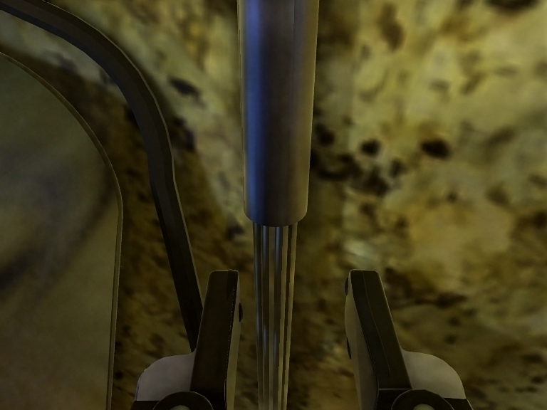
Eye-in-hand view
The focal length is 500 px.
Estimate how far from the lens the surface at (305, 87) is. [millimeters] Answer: Measured from the camera, the surface at (305, 87) is 111 mm away.
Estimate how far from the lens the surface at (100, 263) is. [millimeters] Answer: Measured from the camera, the surface at (100, 263) is 149 mm away.
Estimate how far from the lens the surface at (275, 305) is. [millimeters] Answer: Measured from the camera, the surface at (275, 305) is 150 mm away.
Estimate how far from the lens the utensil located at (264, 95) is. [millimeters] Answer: Measured from the camera, the utensil located at (264, 95) is 109 mm away.
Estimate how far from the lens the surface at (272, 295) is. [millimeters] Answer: Measured from the camera, the surface at (272, 295) is 148 mm away.
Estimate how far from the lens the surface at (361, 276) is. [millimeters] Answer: Measured from the camera, the surface at (361, 276) is 126 mm away.
